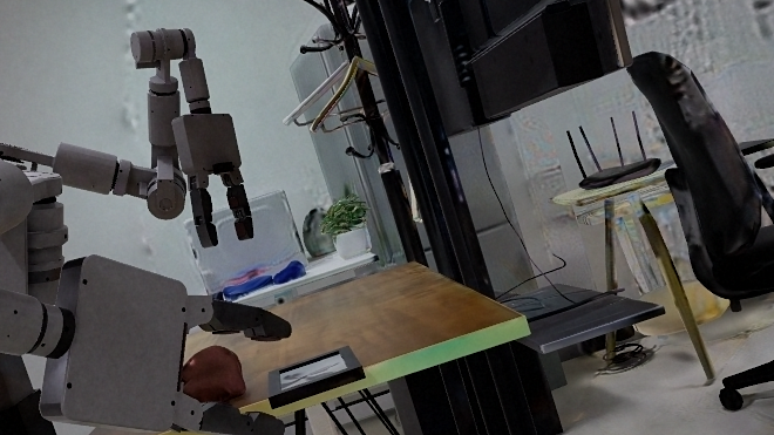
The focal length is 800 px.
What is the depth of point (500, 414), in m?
1.681
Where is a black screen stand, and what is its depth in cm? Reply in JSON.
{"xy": [435, 75], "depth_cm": 162.9}
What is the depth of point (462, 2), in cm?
141.1
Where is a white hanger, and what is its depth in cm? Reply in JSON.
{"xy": [339, 73], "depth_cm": 230.1}
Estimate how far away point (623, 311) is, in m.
1.387
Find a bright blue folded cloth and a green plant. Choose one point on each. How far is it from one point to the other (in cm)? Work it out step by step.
Bright blue folded cloth: at (235, 294), depth ≈ 234.6 cm
Green plant: at (350, 247), depth ≈ 242.9 cm
Gap in the image plane ≈ 36.9 cm
Depth gap = 242.9 - 234.6 = 8.3 cm
Total distance = √(gap in the image plane² + depth gap²) = √(36.9² + 8.3²) = 37.8 cm
